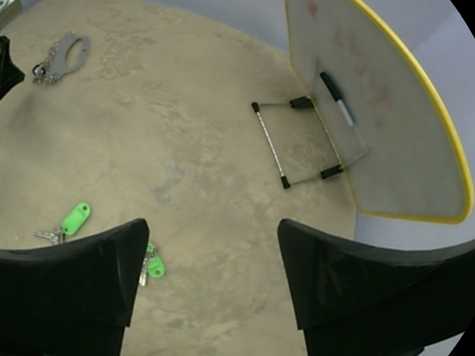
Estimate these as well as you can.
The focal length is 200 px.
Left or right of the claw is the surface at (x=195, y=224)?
Going by the photo, left.

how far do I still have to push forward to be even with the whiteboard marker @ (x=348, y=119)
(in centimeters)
It's 15.0 centimeters.

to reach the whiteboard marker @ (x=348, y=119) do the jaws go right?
Yes

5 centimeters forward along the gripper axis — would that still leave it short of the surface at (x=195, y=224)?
Yes

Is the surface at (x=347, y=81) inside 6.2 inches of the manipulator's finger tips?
No

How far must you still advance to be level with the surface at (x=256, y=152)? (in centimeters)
The surface at (x=256, y=152): 19.2 centimeters.

